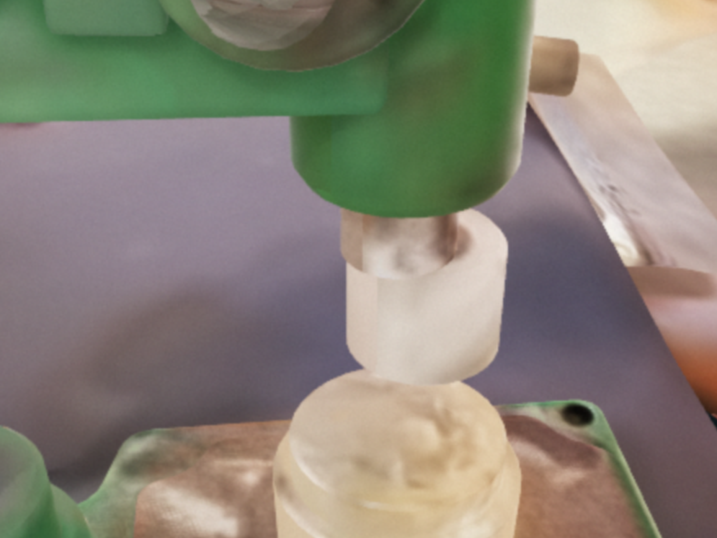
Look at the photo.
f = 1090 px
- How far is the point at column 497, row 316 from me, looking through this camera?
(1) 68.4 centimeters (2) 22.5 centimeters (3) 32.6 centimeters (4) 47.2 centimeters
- 2
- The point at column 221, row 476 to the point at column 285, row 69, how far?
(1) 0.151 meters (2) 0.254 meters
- 1
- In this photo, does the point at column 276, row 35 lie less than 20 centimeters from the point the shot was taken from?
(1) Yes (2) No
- 1
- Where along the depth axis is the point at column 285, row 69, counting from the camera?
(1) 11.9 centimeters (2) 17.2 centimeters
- 2
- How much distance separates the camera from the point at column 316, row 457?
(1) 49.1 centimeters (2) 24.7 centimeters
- 2
